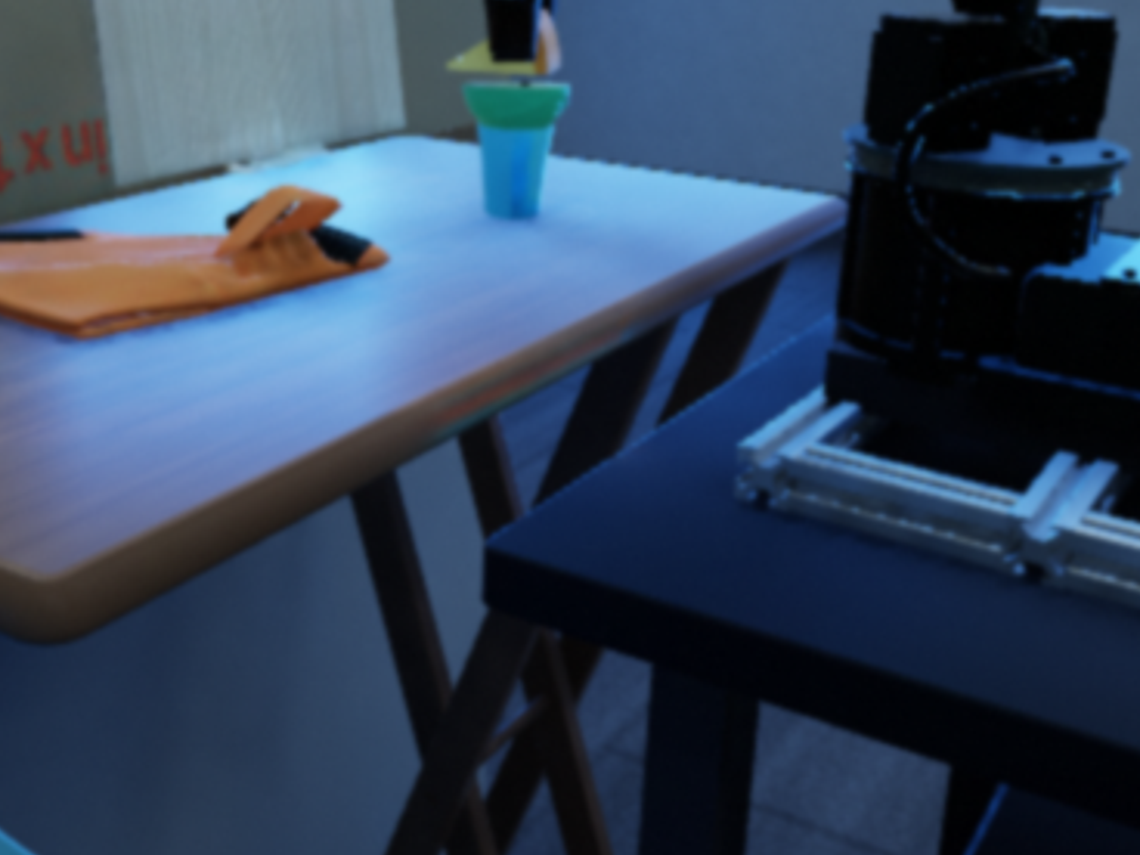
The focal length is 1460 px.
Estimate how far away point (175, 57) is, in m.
0.912
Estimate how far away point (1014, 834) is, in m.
0.766
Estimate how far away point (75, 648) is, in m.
0.915
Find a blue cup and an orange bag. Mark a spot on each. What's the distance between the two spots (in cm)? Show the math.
Blue cup: at (515, 168), depth ≈ 82.0 cm
Orange bag: at (35, 267), depth ≈ 65.5 cm
Difference in the image plane ≈ 23.8 cm
Depth difference = 82.0 - 65.5 = 16.5 cm
Total distance = √(difference in the image plane² + depth difference²) = √(23.8² + 16.5²) = 29.0 cm
